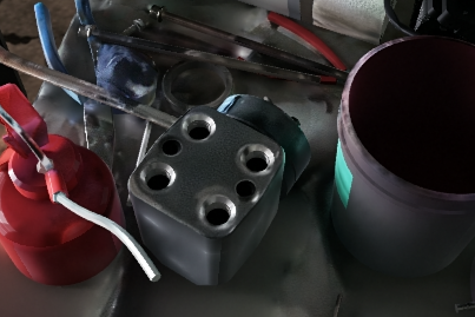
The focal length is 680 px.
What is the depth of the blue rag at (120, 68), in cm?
61.7
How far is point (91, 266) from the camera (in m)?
0.489
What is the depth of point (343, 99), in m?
0.432
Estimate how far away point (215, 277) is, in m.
0.476
